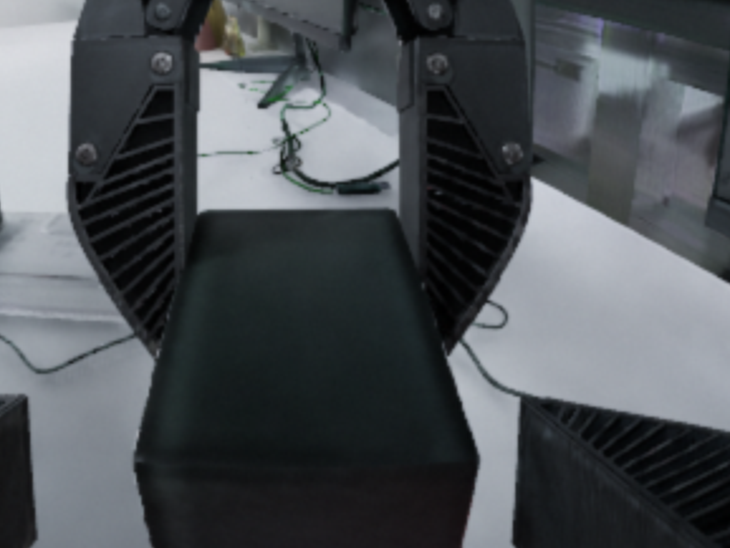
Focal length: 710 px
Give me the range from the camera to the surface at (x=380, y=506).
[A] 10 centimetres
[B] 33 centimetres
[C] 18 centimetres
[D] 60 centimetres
A
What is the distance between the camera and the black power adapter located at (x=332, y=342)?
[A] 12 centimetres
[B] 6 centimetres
A
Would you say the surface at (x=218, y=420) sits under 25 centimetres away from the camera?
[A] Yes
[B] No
A
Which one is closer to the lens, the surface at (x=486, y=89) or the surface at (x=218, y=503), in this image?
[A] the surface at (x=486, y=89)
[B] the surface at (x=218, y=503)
B
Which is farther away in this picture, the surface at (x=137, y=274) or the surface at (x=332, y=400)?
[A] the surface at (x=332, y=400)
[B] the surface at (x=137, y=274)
B
